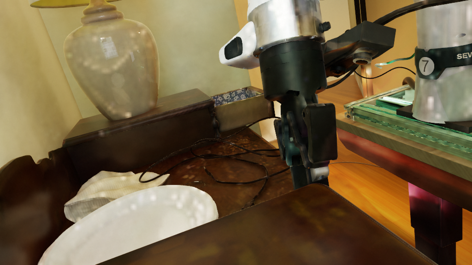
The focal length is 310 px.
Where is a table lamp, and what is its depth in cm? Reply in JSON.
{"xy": [104, 71], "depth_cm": 71.9}
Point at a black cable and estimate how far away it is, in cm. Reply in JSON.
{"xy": [249, 203], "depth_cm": 50.5}
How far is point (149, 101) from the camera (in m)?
0.816
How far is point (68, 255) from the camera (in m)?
0.450
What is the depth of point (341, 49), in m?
0.358
